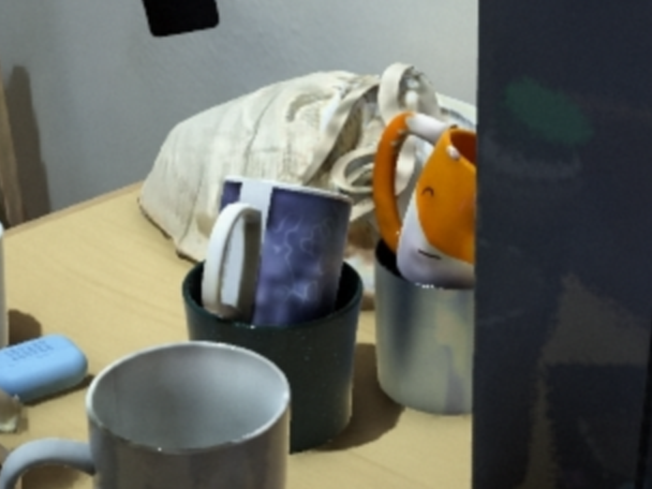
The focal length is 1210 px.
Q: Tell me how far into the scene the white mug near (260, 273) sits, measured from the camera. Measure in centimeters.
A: 67.9
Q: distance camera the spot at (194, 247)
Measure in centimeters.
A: 92.4
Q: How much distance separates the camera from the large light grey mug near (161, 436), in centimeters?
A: 59.3
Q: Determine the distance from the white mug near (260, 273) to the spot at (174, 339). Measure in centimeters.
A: 16.6
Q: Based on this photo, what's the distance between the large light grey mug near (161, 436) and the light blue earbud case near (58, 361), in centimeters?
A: 18.6
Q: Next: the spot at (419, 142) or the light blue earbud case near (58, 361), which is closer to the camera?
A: light blue earbud case near (58, 361)
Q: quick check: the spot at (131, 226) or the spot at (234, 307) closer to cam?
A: spot at (234, 307)
